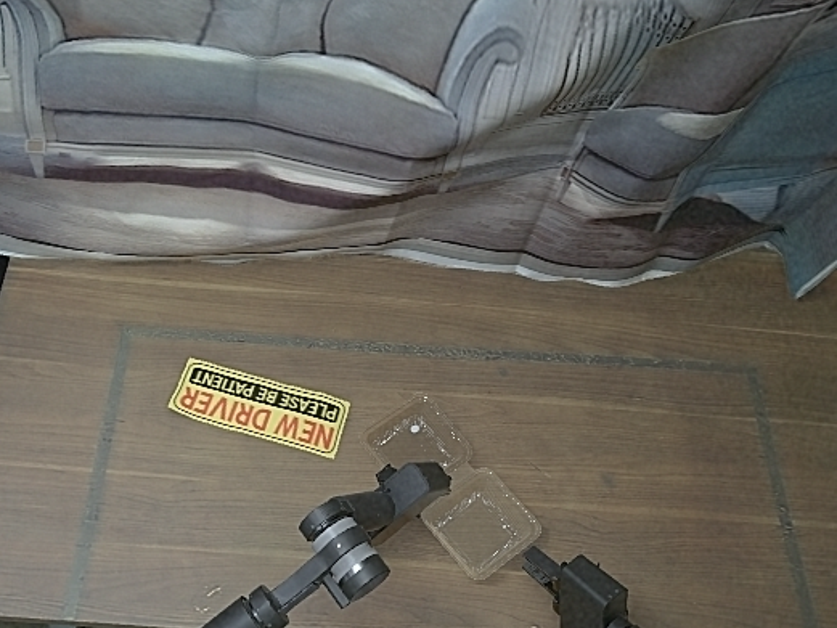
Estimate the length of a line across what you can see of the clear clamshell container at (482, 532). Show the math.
Real span ≈ 27.8 cm
Opposite edges: (388, 410), (509, 558)
Span in pixels = √((509 - 388)² + (558 - 410)²) = 191 px
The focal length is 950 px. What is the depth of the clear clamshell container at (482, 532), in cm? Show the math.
Distance from the camera = focal length · real span / span in pixels = 950 · 27.8 / 191 = 138.3 cm
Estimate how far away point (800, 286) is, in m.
1.611
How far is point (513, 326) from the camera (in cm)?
160.2
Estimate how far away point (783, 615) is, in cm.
136.8
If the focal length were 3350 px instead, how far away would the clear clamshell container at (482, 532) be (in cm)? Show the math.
Distance from the camera = focal length · real span / span in pixels = 3350 · 27.8 / 191 = 487.6 cm
